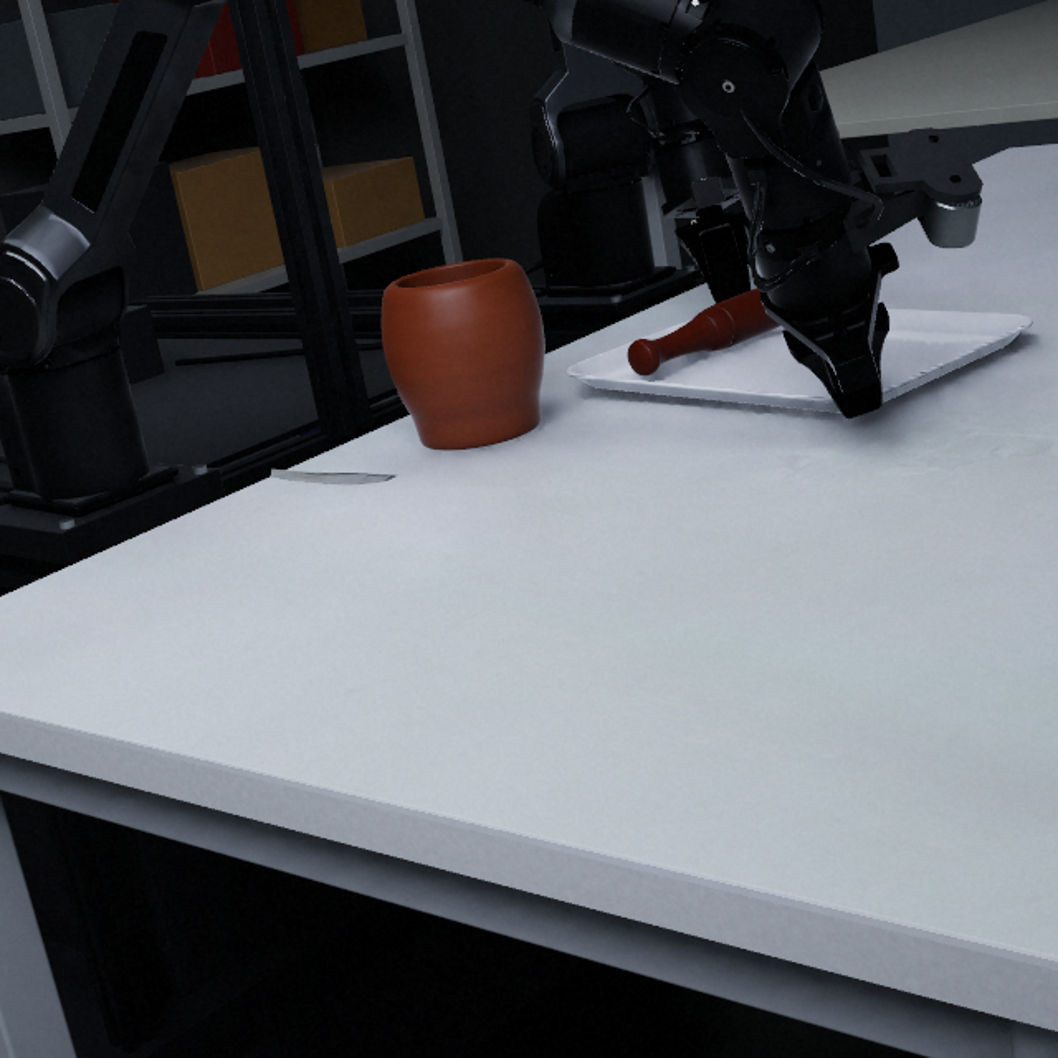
- depth at the terracotta-orange mortar: 107.6 centimetres
- the reddish-brown pestle camera distance: 118.1 centimetres
- the terracotta-orange mortar - width: 10.1 centimetres
